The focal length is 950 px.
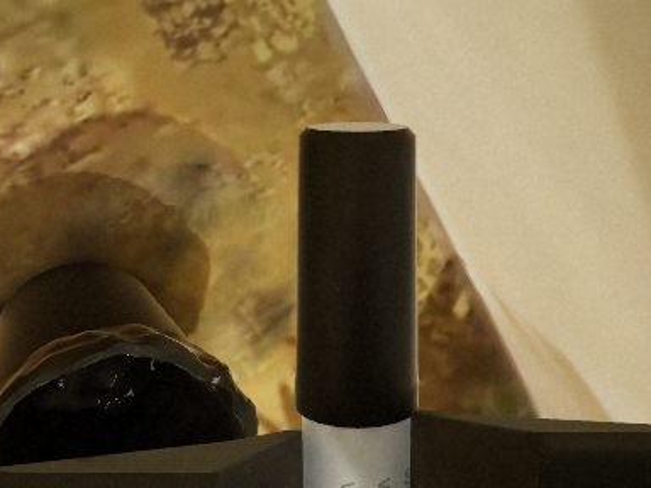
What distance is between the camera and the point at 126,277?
105.9 cm

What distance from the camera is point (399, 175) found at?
0.123m

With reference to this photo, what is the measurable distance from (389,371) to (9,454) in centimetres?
93.5

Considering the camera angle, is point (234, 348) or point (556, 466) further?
point (234, 348)

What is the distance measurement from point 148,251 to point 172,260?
3.1 centimetres

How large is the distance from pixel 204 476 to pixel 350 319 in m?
0.059

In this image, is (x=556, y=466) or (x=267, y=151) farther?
(x=267, y=151)

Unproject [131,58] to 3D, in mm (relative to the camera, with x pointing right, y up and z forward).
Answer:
(-198, 190, 972)

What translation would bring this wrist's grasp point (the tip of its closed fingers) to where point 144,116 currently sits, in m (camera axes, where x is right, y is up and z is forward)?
(-0.196, 0.168, 0.863)

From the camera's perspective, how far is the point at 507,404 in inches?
55.98

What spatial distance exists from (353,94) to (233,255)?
9.32 inches

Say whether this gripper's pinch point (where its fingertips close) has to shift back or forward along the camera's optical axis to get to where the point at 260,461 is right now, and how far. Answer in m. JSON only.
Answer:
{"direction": "back", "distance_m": 0.053}

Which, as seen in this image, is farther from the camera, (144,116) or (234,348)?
(234,348)

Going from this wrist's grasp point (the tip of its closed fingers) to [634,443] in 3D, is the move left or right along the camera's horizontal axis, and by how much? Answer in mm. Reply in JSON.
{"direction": "right", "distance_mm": 17}

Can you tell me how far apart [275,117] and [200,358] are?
1.007 ft

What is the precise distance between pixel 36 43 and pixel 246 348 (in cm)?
46.1

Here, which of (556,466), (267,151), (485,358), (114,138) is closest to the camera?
(556,466)

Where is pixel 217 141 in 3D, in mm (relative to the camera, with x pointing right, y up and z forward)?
(-119, 113, 1049)

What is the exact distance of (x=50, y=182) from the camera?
3.291 ft

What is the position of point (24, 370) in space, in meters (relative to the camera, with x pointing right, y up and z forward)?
(-0.263, -0.110, 0.832)

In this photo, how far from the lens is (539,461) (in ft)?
0.210

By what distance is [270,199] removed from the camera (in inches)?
43.62

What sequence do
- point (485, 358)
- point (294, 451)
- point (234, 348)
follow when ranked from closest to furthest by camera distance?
point (294, 451), point (234, 348), point (485, 358)

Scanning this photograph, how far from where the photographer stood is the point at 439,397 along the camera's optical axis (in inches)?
53.67

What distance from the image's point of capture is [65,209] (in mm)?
1023

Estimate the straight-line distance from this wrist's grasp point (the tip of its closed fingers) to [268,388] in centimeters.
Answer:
111.4

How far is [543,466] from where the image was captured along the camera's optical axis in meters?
0.064
